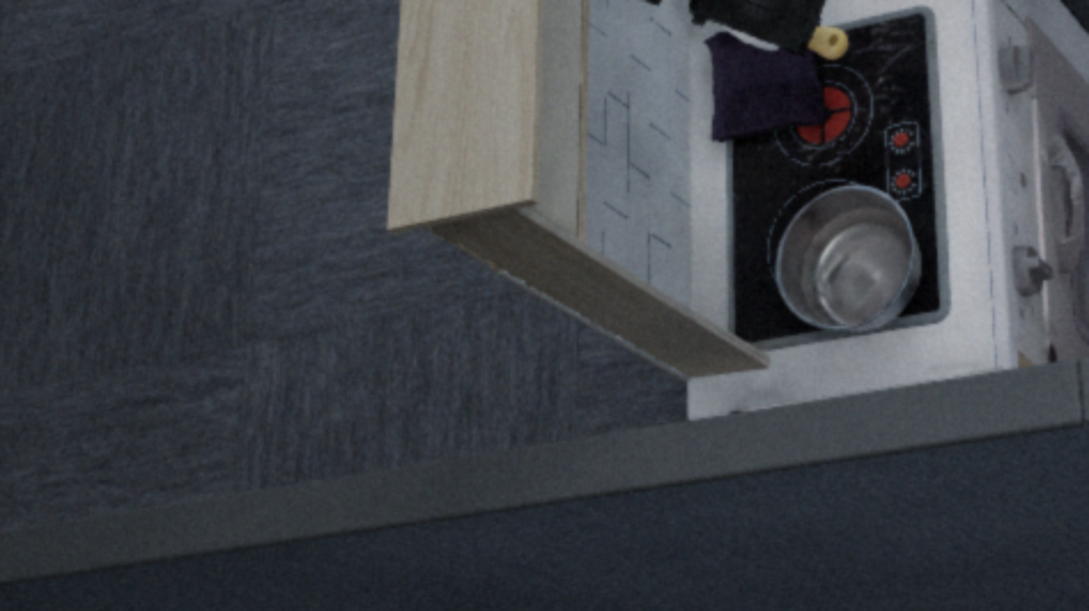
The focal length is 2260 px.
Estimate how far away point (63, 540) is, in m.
1.790
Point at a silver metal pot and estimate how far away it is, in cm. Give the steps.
Pixel: (853, 228)
Edges: (847, 186), (847, 330)
Apparent span = 330 - 186 = 144 px
Real span: about 11.9 cm
Distance = focal length * real span / apparent span = 2260 * 11.9 / 144 = 186.8 cm
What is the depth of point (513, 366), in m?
2.732
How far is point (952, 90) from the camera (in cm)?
186.1
